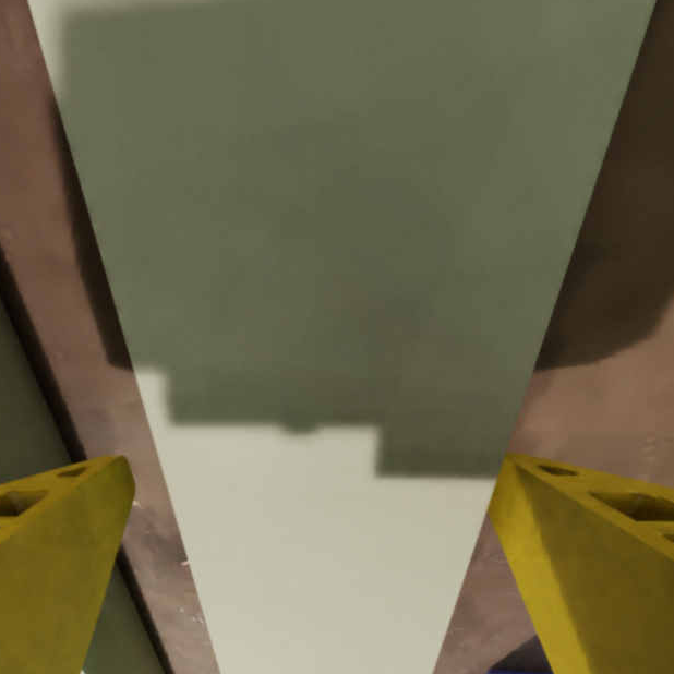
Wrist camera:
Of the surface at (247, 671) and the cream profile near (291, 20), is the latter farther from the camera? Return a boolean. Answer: false
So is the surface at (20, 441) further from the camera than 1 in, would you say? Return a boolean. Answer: true
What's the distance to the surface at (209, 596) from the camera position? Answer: About 95 mm.
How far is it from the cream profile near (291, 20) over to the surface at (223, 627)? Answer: They're about 151 mm apart.
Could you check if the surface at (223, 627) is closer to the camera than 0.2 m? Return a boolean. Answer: true
